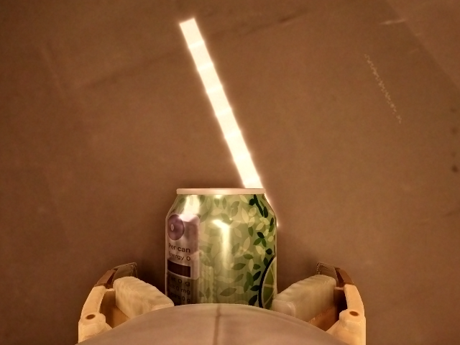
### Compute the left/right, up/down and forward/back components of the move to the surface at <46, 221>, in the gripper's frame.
Measured from the fingertips in the end effector's frame, the surface at <46, 221> lies 12.9 centimetres to the left, 3.1 centimetres up and 1.6 centimetres forward.

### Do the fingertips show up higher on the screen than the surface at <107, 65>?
No.

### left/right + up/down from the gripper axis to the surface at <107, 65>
Aligning the claw with the surface at <107, 65> in the gripper's frame takes 8.8 centimetres to the left and 14.4 centimetres up.

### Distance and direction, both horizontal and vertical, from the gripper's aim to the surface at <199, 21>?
2.0 centimetres to the left and 17.8 centimetres up, then it's aligned.

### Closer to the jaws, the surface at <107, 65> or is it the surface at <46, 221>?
Should be the surface at <46, 221>.

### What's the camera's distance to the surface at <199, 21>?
Somewhere near 20.5 centimetres.

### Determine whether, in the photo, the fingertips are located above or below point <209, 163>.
In the photo, the fingertips are below point <209, 163>.

